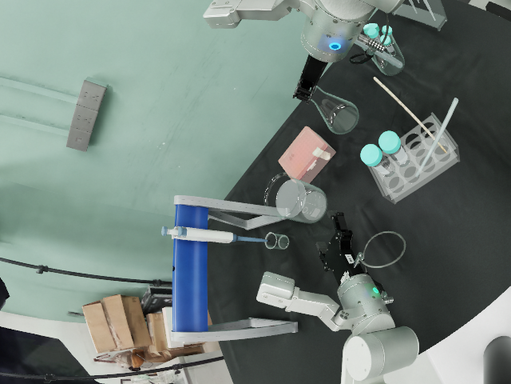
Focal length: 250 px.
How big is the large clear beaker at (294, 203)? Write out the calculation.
Actual size ~ 13.6 cm
Edges: (265, 188), (321, 217)
Apparent size = sqrt((321 - 265)**2 + (217 - 188)**2) = 63 px
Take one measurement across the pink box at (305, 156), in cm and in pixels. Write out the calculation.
Actual size ~ 9.5 cm
Edges: (290, 144), (321, 169)
Apparent size = sqrt((321 - 290)**2 + (169 - 144)**2) = 40 px
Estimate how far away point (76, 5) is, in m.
0.42
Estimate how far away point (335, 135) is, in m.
0.55
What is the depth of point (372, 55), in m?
0.22
